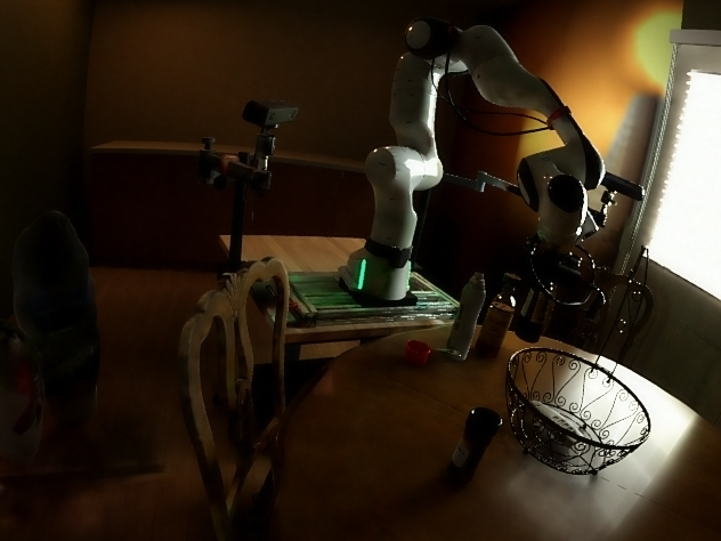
Query: Depth reading at the dark sauce bottle near (535, 299)?
Result: About 40 in.
Query: Depth estimate for the wire basket near (645, 411), please.
Result: Roughly 27 in from the viewpoint.
Query: Camera-to-pixel (95, 438) range?
Result: Roughly 54 in.
Query: I'd like the distance from the camera to pixel (510, 190).
Result: About 54 in.
Query: Is pixel (341, 250) more remote from the camera than pixel (570, 413)? True or false?
Result: True
Query: How far off is the wire basket near (645, 411) from the dark sauce bottle near (535, 299)?
Result: Estimated: 16 in.
Query: Is the camera more than 38 in away from pixel (361, 475)? True or false?
Result: False
